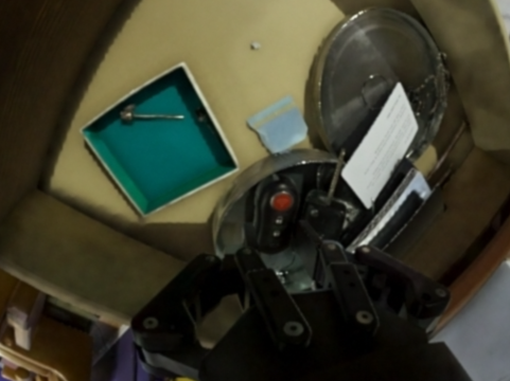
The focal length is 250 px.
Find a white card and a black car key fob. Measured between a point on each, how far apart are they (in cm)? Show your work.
White card: pixel (394, 125), depth ≈ 14.9 cm
Black car key fob: pixel (276, 189), depth ≈ 15.8 cm
Difference in the image plane ≈ 10.3 cm
Depth difference = 15.8 - 14.9 = 0.9 cm
Distance = √(difference in the image plane² + depth difference²) = √(10.3² + 0.9²) = 10.3 cm
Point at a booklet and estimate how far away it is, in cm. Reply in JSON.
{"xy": [409, 225], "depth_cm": 14.3}
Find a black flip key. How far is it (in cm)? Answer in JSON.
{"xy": [324, 221], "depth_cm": 16.8}
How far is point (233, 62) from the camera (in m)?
0.134
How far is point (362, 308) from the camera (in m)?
0.073
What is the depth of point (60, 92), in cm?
11.7
